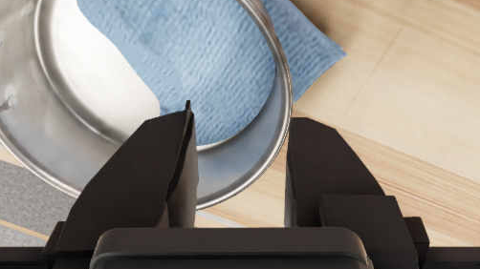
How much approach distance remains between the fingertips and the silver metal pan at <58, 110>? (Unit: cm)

About 4.4 cm.

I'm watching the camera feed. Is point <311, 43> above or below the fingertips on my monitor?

Above.

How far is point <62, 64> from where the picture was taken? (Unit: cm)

About 16.0 cm.

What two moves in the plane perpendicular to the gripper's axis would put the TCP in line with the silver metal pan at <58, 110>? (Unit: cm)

Left by 6.8 cm, down by 1.8 cm.

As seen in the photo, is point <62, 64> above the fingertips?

Yes.

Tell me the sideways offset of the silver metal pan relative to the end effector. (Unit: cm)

Left by 6.8 cm.

